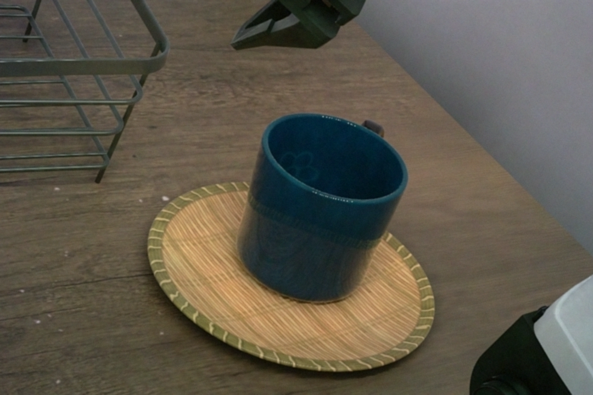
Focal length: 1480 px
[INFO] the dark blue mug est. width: 8.7 centimetres.
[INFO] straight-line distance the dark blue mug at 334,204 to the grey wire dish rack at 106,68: 15.5 centimetres.
